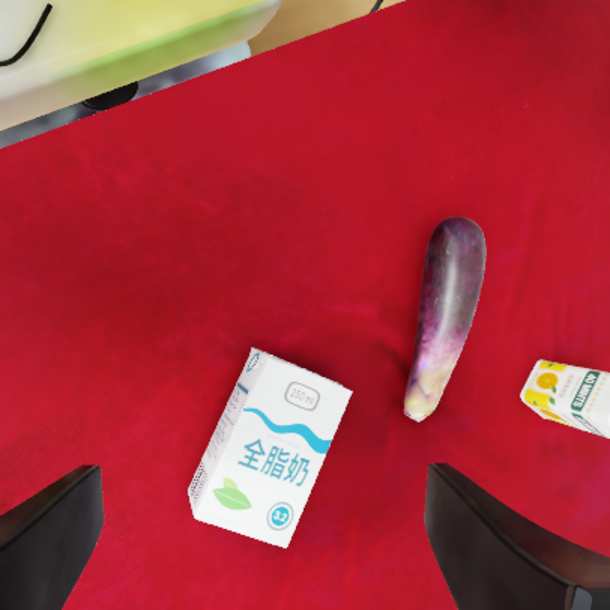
Can you tell how far the surface at (534,567) is from the camera? Roughly is fine. Spell it out. -> four inches
Estimate the distance from the camera to the eggplant at (451,308). Roughly is fine. Spell it out. -> thirteen inches
What's the camera's distance to the surface at (362,455)? Roughly is fine. Spell it out. -> fourteen inches
Which one's nearer, the surface at (532,452) or the surface at (24,609)? -> the surface at (24,609)
